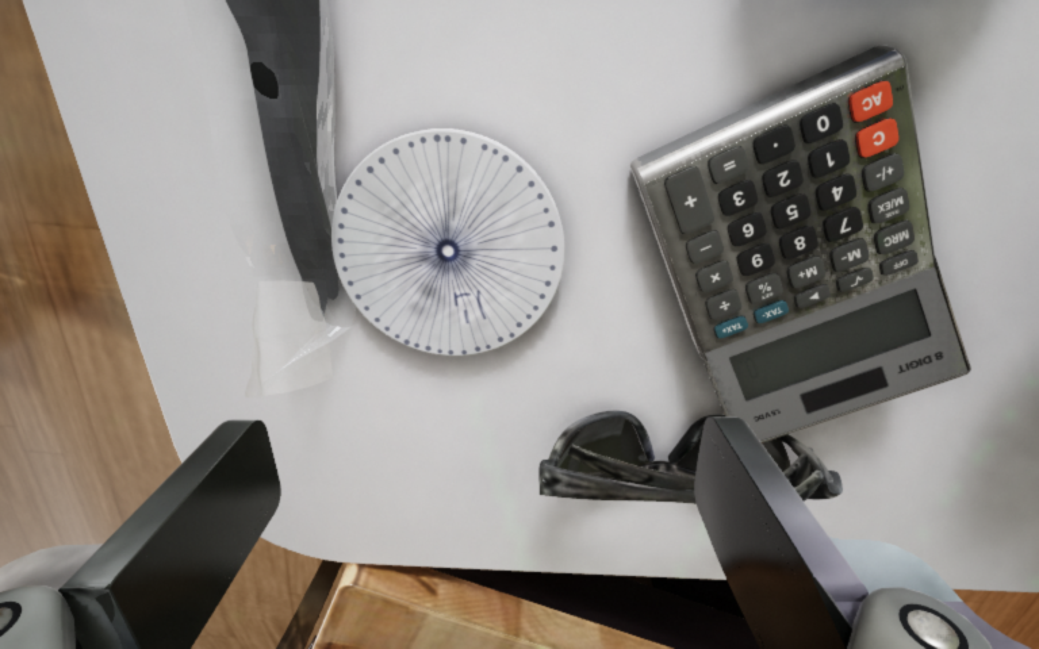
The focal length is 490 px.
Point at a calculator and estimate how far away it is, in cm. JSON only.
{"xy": [755, 229], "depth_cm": 19.9}
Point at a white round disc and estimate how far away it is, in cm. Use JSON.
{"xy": [407, 250], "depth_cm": 21.3}
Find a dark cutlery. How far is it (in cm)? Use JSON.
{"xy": [291, 142], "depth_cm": 18.2}
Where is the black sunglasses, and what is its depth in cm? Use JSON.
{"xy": [601, 468], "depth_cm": 21.2}
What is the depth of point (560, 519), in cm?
29.2
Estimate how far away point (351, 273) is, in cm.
21.8
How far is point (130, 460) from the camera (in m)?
1.22
